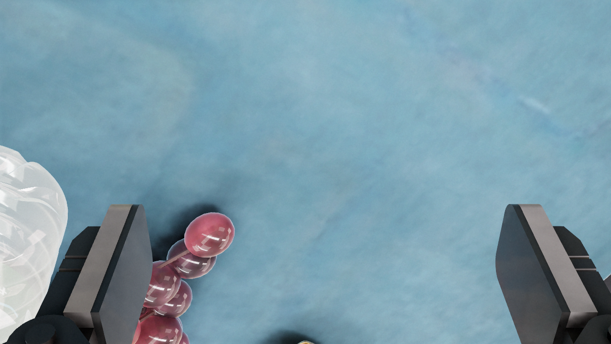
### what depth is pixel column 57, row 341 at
approximately 4.4 inches

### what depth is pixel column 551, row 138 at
approximately 12.7 inches

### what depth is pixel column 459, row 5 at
approximately 10.4 inches

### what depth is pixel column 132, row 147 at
approximately 10.4 inches

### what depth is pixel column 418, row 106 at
approximately 11.4 inches

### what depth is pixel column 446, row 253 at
approximately 13.9 inches

